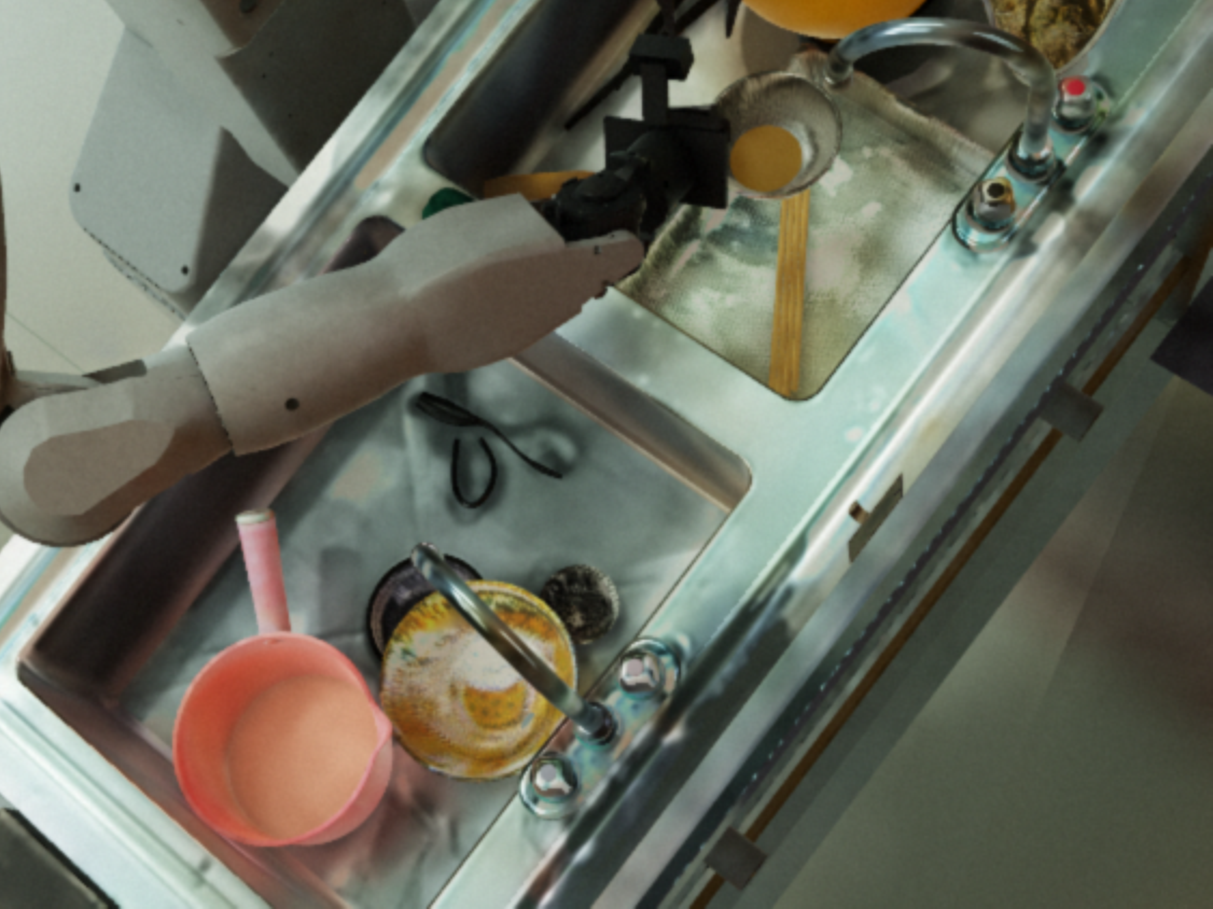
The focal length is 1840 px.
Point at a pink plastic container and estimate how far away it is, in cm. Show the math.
Position in the image: (246, 746)
Edges: (172, 741), (335, 649)
Span in the image = sqrt((335 - 172)^2 + (741 - 649)^2) = 187 px
Real span: about 16.0 cm
Distance from the camera = focal length * real span / span in the image = 1840 * 16.0 / 187 = 157.4 cm
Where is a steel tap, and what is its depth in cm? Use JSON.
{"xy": [595, 737], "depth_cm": 135.4}
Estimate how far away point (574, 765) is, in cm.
137.2
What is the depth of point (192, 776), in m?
1.567
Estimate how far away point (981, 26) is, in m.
1.248
